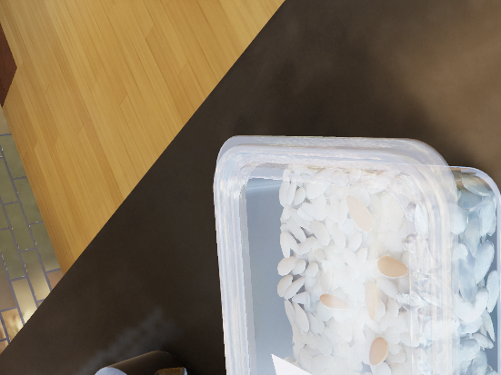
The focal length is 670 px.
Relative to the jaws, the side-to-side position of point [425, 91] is 58 millimeters right.
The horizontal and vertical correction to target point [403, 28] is 49 millimeters right and 93 millimeters up.
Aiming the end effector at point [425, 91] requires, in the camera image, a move up.
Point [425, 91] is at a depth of 308 millimeters.
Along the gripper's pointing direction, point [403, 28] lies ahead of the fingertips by 167 millimeters.
